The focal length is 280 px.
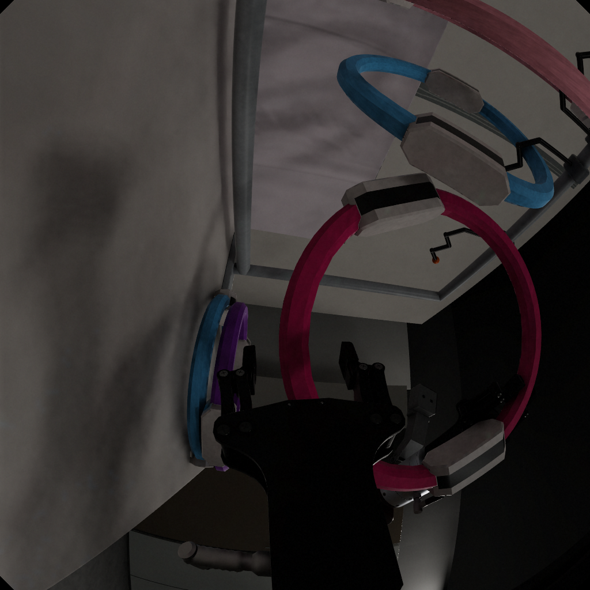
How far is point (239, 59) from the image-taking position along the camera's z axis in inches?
7.80

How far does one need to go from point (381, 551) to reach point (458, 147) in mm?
227

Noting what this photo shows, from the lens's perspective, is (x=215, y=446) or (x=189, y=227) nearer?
(x=189, y=227)

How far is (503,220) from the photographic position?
92.2 cm

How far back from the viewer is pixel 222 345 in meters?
0.329

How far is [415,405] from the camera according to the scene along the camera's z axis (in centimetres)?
36.6

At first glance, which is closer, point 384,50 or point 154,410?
point 154,410

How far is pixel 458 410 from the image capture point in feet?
0.832

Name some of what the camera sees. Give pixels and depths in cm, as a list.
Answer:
- rack [244,120]: 26.4 cm
- dark pink ring [481,442]: 18.9 cm
- blue ring [487,174]: 15.7 cm
- light pink ring [446,15]: 9.3 cm

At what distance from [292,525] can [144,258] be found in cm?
18.2

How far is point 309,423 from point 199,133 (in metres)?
0.270

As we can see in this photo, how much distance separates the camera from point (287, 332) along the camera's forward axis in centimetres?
19.6

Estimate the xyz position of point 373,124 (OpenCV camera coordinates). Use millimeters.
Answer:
(156, -339, 471)

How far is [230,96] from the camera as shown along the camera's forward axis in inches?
12.34

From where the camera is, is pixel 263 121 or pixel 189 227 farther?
pixel 263 121

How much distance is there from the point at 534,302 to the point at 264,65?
0.541m

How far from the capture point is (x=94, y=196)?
0.106 metres

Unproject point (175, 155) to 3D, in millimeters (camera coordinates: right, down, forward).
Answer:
(-97, -114, 195)
